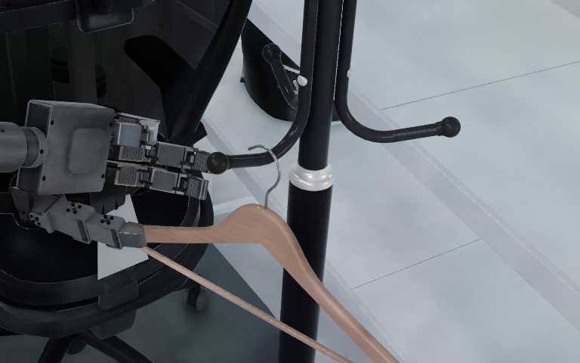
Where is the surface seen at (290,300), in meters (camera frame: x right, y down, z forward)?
(0.000, 0.140, 1.067)

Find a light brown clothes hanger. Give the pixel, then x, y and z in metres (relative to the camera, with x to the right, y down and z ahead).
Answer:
(274,237), at (-0.016, 0.058, 0.945)

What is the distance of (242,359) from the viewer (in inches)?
82.04

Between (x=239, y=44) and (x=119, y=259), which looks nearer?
(x=119, y=259)

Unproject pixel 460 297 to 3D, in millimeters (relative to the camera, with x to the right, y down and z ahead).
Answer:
(338, 230, 1796)

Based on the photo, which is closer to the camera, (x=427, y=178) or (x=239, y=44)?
(x=427, y=178)

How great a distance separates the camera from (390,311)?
176.6 cm

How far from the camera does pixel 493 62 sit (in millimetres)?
1722

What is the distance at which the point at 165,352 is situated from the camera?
2.088 m

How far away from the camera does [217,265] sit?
234.5cm

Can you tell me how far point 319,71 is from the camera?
2.907ft

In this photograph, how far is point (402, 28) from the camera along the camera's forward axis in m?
1.818

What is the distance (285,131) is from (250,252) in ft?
2.156

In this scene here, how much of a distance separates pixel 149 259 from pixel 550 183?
0.683 metres

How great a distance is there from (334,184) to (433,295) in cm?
40.5

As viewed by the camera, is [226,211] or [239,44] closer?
[239,44]

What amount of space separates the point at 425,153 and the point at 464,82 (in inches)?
10.10

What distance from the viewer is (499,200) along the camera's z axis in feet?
4.476
